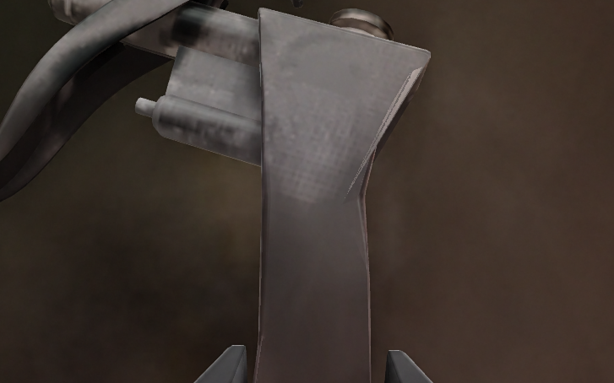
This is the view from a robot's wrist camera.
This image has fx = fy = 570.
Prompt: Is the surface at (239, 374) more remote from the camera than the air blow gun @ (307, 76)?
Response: no

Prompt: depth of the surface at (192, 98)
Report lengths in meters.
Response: 0.124m

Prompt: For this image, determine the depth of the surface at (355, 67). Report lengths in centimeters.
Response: 12.2cm

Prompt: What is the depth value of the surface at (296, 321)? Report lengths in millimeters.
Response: 106mm

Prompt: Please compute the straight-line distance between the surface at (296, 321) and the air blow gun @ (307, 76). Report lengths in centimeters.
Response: 5.1cm

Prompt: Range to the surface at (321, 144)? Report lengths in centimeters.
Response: 11.7cm

